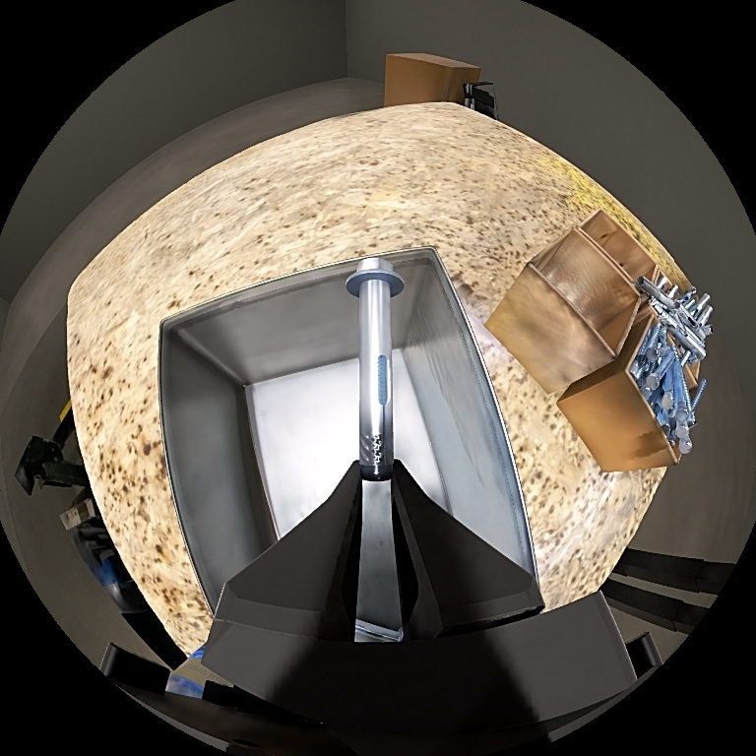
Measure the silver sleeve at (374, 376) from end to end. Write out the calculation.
Actual size ≈ 6.9 cm
Opposite edges: (373, 279), (376, 465)
Apparent size = sqrt((376 - 373)^2 + (465 - 279)^2) = 186 px
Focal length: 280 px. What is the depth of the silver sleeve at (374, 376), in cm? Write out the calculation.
Depth = focal length * actual size / apparent size = 280 * 6.9 / 186 = 10.4 cm
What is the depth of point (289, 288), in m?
0.161
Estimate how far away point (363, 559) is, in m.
0.215
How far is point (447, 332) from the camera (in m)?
0.170
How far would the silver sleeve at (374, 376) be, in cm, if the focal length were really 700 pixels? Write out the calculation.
Depth = focal length * actual size / apparent size = 700 * 6.9 / 186 = 26.0 cm
